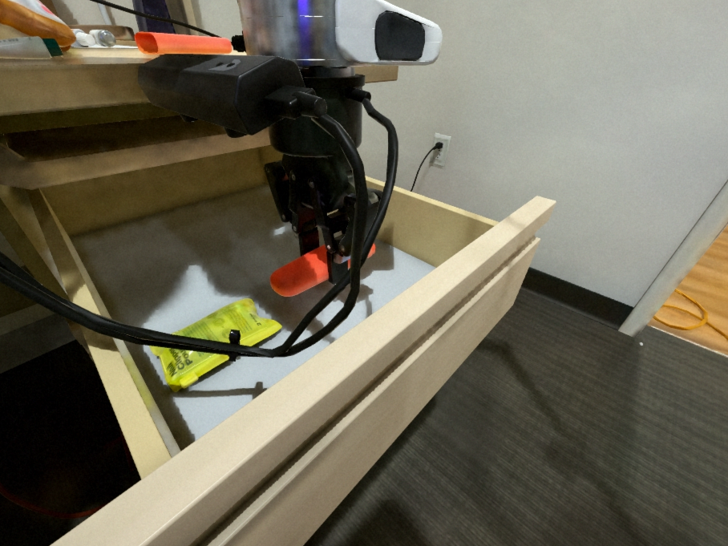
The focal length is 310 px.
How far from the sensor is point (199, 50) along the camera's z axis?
1.196ft

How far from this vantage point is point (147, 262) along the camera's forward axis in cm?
38.1

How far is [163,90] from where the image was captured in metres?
0.17

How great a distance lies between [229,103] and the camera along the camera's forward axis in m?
0.13

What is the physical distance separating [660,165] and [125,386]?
1.20 metres

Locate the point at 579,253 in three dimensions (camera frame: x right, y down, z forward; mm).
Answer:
(729, -65, 1066)

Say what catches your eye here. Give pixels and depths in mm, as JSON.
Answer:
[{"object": "coral-red case", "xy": [310, 268], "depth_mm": 299}, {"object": "small white tube", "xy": [27, 48], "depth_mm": 222}]

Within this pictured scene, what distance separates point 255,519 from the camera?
0.426 ft

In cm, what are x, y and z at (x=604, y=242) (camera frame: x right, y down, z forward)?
(76.5, -9.7, 100.5)

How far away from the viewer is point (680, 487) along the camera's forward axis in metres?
0.70

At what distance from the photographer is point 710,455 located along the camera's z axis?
29.98 inches

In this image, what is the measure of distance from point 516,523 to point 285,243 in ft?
2.37

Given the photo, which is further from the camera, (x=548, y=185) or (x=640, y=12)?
(x=548, y=185)

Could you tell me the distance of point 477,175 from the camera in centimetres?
117.9

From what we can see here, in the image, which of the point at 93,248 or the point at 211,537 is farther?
the point at 93,248

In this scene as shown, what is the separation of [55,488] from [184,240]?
0.69 m

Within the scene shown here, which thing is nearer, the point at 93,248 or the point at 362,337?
the point at 362,337

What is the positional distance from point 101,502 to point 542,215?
3.116 ft
